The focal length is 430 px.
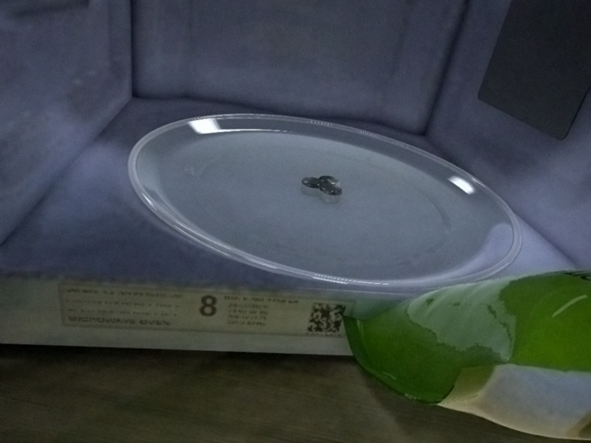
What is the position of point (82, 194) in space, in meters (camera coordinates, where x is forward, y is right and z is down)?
(0.214, -0.105, -0.014)

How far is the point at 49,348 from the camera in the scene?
0.189 metres

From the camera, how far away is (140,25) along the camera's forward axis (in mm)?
350

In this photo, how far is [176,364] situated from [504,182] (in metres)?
0.244

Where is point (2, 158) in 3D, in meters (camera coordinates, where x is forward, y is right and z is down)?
(0.177, -0.120, -0.026)

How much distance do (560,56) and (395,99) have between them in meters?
0.169

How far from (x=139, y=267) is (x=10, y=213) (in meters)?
0.058

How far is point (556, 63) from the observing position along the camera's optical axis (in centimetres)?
26.7

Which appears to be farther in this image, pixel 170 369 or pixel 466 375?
pixel 170 369

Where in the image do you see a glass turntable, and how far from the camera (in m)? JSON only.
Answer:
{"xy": [311, 232], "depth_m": 0.236}

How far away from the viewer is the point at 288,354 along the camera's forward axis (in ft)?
0.685

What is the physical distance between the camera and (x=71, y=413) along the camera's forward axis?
16.4 centimetres

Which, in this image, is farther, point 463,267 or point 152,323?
point 463,267

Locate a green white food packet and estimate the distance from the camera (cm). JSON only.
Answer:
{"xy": [477, 361], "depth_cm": 9.4}

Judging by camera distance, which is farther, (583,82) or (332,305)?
(583,82)

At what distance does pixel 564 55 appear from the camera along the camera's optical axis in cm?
26.1

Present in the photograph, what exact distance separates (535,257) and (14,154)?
26.1 cm

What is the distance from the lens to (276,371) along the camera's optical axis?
0.198m

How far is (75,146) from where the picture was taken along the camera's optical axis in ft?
0.800
